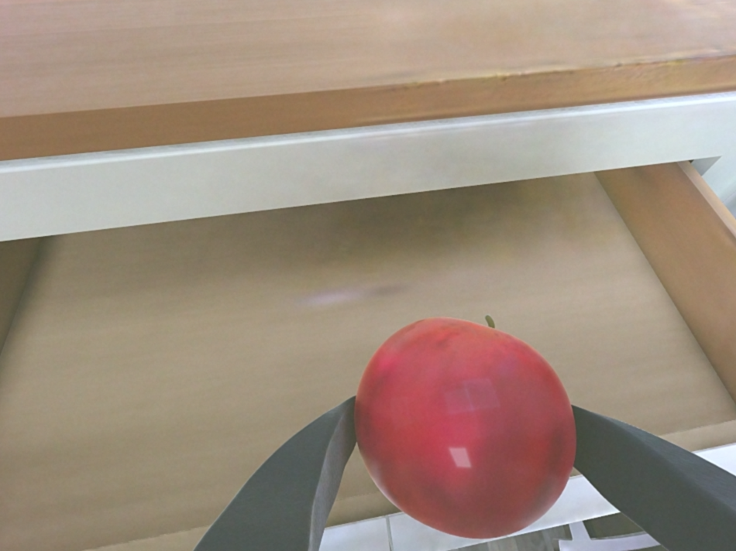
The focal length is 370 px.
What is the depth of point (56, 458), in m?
0.296
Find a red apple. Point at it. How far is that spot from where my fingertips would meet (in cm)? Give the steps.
Where the fingertips would meet: pixel (453, 415), depth: about 15.1 cm
Red apple: pixel (503, 422), depth: about 10.5 cm
Ahead = object depth - fingertip depth = 10.5 - 15.1 = -4.6 cm
Right of the fingertips: about 0.6 cm
Down from the fingertips: about -1.6 cm
Distance = sqrt(ahead^2 + right^2 + down^2) = sqrt((-4.6)^2 + 0.6^2 + (-1.6)^2) = 4.9 cm
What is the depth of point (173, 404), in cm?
31.9
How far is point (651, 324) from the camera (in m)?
0.369
